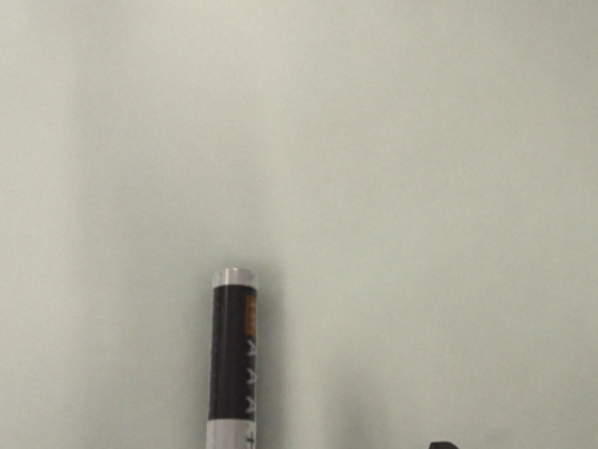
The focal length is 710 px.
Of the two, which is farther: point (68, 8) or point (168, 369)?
point (68, 8)

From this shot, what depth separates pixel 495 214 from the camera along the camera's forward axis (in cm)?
17.9

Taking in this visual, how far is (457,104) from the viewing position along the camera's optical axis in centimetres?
19.1

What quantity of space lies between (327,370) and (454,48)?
95 mm

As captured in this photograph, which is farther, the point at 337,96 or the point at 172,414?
the point at 337,96

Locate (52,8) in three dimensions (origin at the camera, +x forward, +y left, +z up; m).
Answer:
(0.195, 0.068, 0.059)

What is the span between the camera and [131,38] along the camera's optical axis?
0.193 metres

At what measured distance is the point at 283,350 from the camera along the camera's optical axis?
16.1 centimetres

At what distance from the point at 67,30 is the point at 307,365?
11.1cm

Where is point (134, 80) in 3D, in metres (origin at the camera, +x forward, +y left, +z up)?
(0.187, 0.044, 0.038)

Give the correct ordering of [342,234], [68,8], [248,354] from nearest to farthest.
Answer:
[248,354] < [342,234] < [68,8]

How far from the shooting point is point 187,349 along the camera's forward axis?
0.160 metres

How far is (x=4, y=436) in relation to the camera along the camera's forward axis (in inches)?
5.85

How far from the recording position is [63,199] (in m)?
0.172

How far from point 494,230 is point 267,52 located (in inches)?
2.95

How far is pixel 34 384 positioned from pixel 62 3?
106 mm

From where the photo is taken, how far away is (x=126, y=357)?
158mm
